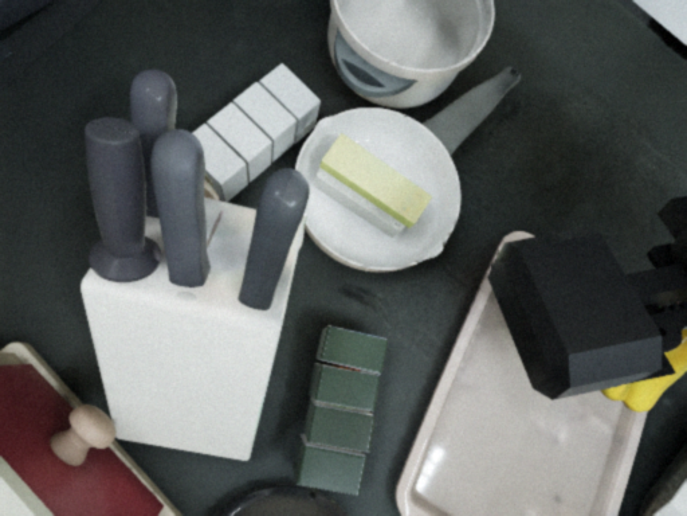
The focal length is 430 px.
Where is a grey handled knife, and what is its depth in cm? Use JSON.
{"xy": [270, 261], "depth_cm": 14.1}
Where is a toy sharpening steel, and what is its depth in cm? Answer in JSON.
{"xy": [128, 172], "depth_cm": 13.0}
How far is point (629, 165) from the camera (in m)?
0.373
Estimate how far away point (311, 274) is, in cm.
30.5
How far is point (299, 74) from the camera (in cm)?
33.5
